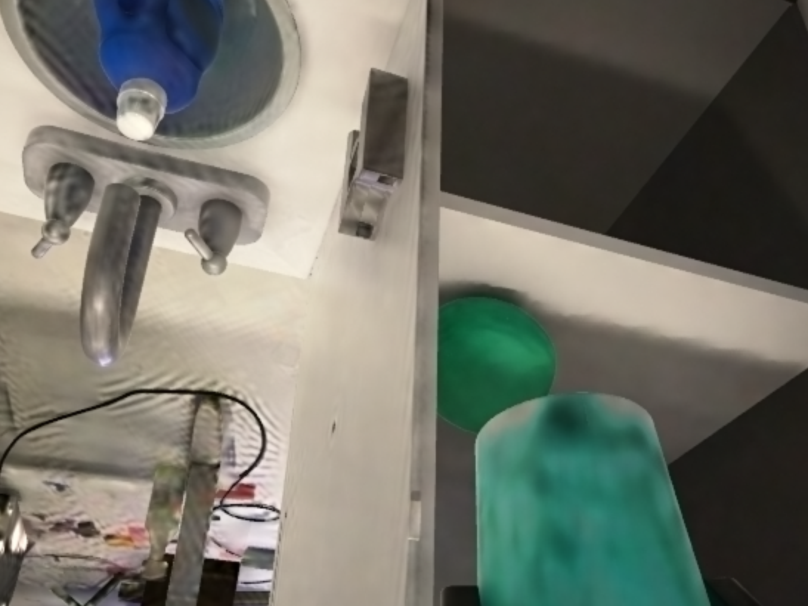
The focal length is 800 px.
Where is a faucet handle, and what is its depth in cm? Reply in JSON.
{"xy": [222, 220], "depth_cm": 53.6}
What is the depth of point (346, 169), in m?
0.403
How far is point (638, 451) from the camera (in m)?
0.155
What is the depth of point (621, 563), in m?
0.138
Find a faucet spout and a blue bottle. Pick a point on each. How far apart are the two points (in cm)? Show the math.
Faucet spout: at (118, 274), depth ≈ 41.4 cm
Blue bottle: at (158, 19), depth ≈ 42.5 cm
Difference in the image plane ≈ 13.7 cm
Depth difference = 42.5 - 41.4 = 1.1 cm
Total distance = √(difference in the image plane² + depth difference²) = √(13.7² + 1.1²) = 13.7 cm
